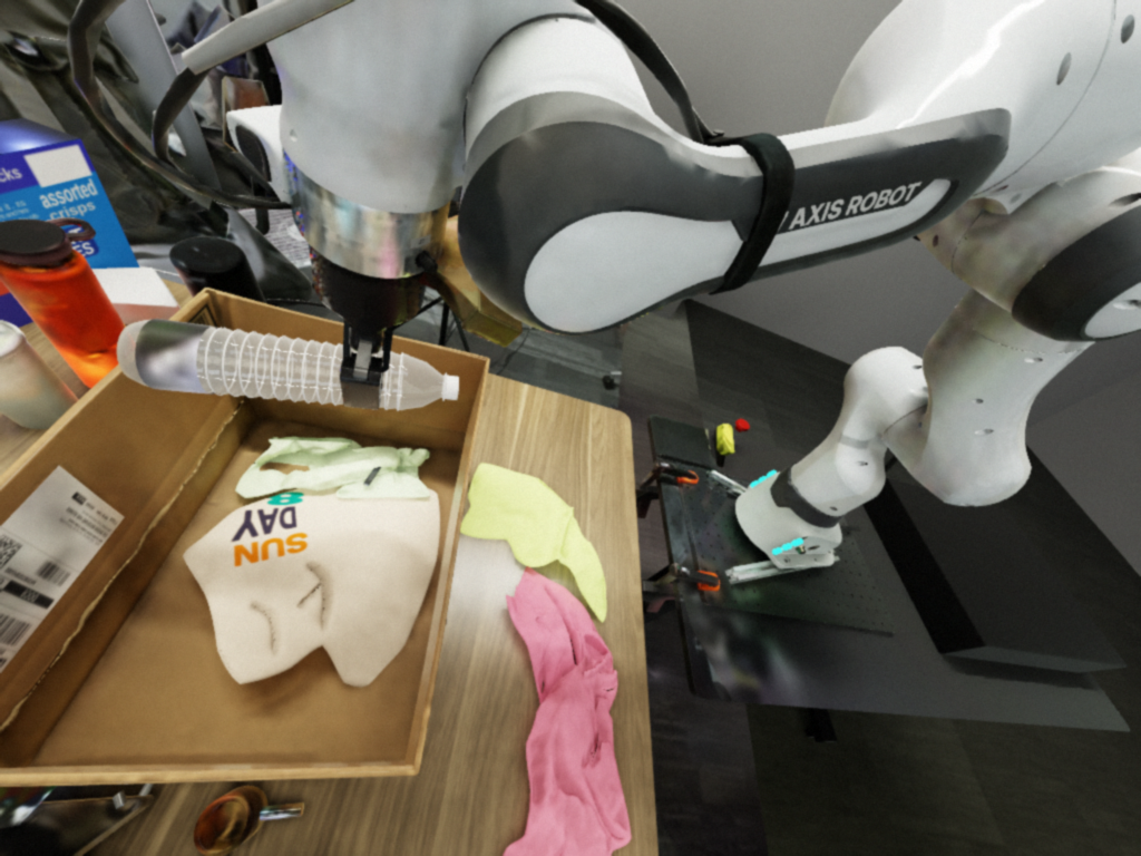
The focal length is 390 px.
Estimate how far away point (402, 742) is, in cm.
47.5
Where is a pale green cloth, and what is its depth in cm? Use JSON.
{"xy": [328, 455], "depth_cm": 65.4}
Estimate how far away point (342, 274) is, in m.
0.245
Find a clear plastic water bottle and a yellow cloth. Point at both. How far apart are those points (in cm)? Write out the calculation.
Clear plastic water bottle: at (275, 365), depth ≈ 34.3 cm
Yellow cloth: at (506, 514), depth ≈ 70.6 cm
Offset in the image plane ≈ 25.6 cm
Depth offset = 70.6 − 34.3 = 36.3 cm
Distance = √(offset in the image plane² + depth offset²) = √(25.6² + 36.3²) = 44.4 cm
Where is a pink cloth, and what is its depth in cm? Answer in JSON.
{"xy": [582, 830], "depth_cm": 47.9}
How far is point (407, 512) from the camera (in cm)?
60.9
